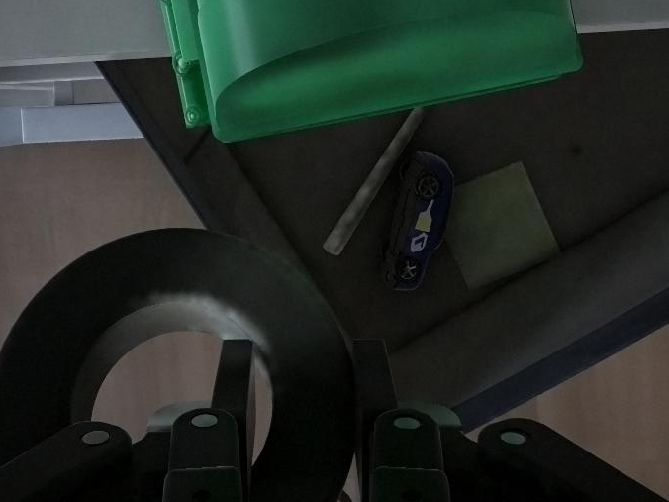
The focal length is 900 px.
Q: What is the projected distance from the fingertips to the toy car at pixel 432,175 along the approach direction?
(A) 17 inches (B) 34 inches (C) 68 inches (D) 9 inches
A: D
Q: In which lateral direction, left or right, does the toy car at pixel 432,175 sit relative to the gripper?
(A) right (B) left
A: A
